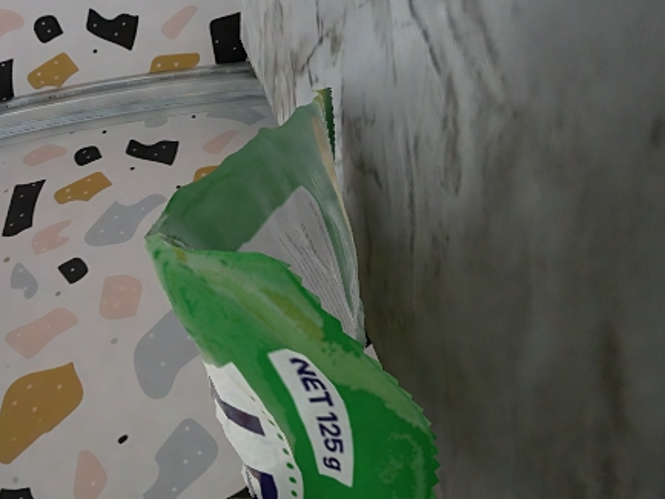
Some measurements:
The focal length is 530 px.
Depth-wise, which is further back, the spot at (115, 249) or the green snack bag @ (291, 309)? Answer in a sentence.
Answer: That would be the spot at (115, 249).
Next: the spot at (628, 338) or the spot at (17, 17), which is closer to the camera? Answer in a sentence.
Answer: The spot at (628, 338) is closer to the camera.
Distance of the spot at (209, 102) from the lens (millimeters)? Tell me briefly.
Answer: 407 millimetres.
